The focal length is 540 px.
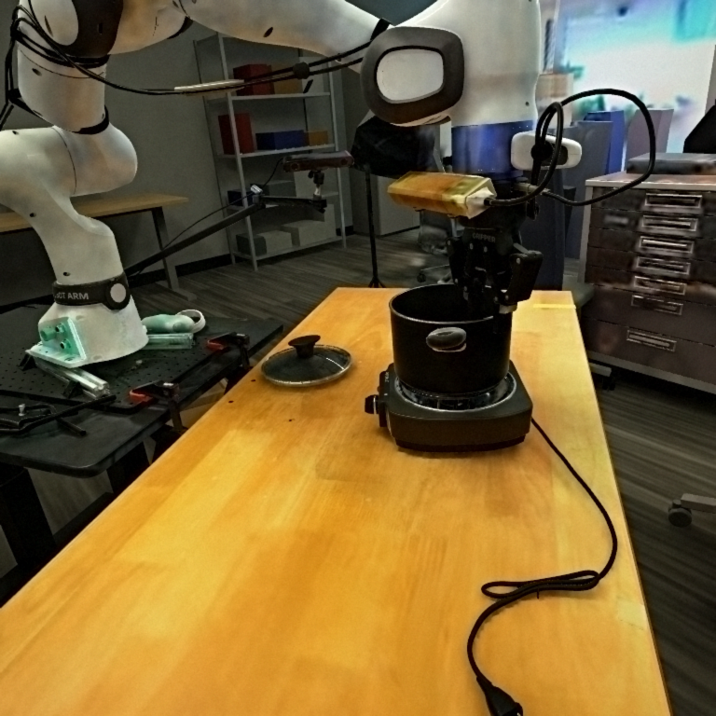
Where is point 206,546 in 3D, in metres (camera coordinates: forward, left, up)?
(0.591, 0.167, -0.208)

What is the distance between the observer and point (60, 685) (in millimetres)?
453

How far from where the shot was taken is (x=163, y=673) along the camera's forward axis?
457mm

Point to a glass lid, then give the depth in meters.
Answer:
(309, 370), 0.935 meters

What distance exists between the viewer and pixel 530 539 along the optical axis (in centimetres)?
56.6

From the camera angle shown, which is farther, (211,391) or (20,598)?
(211,391)

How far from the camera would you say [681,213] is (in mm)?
1893

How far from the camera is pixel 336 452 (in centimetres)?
74.0

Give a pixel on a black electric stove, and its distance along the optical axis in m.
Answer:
(476, 425), 0.679 m

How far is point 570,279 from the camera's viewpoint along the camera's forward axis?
233.3 centimetres

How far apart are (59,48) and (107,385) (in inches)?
19.78

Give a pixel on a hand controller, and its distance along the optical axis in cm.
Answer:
[179,324], 116.8 cm

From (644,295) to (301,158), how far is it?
4.909 feet

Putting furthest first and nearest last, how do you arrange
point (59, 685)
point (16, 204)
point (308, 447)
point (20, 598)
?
point (16, 204) > point (308, 447) > point (20, 598) > point (59, 685)

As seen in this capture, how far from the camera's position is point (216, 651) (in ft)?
1.550

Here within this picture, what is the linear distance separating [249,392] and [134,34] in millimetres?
535

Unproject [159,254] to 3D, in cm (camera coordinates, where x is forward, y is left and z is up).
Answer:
(143.3, 52.8, 27.5)

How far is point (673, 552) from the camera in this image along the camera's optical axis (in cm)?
147.8

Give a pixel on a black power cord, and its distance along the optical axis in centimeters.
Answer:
[505,702], 39.5 centimeters

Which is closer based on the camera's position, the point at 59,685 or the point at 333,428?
the point at 59,685

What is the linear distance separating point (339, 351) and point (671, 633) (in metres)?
1.039
